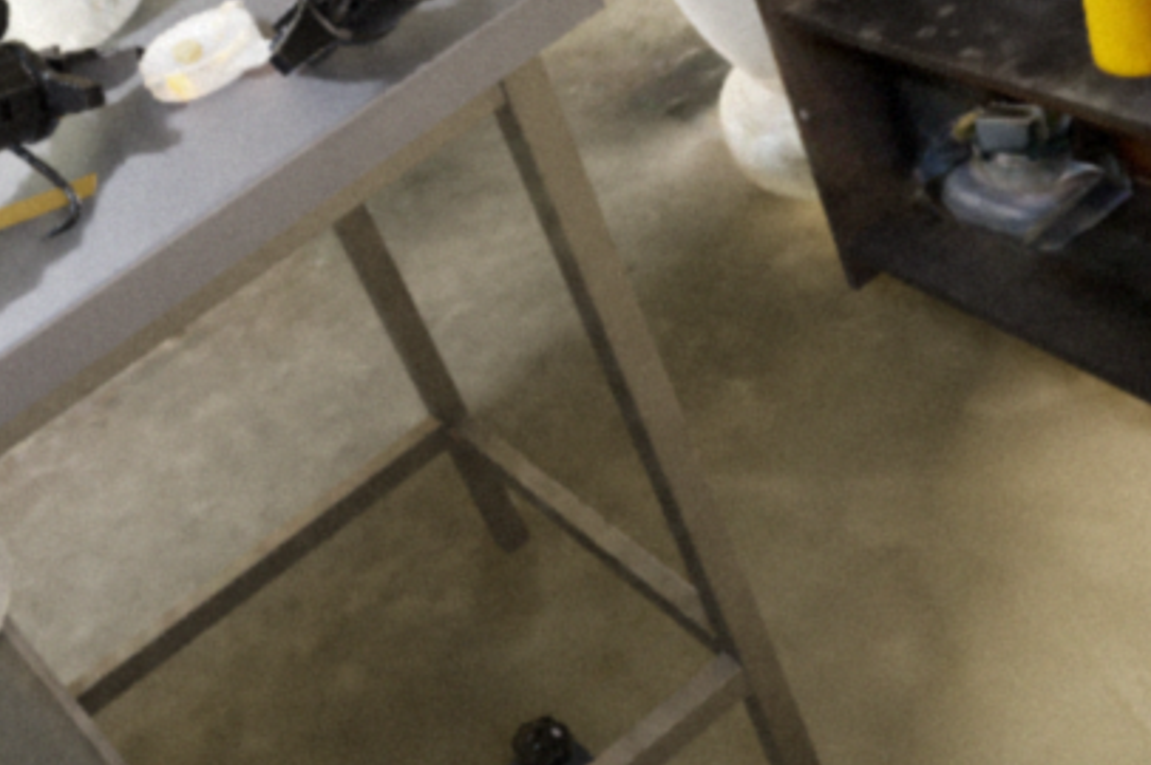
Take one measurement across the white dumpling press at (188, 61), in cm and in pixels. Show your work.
Actual size: about 8.9 cm
Endpoints: (145, 86), (254, 25)
Size in the image = sqrt((254 - 145)^2 + (86 - 25)^2) = 125 px
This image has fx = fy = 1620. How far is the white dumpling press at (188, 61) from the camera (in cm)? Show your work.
Depth = focal length * actual size / size in the image = 1620 * 8.9 / 125 = 115.3 cm
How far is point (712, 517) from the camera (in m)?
1.393
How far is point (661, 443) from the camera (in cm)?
133.1
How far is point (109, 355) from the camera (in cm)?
105.9
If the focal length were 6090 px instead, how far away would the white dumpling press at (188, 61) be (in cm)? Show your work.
Depth = focal length * actual size / size in the image = 6090 * 8.9 / 125 = 433.6 cm
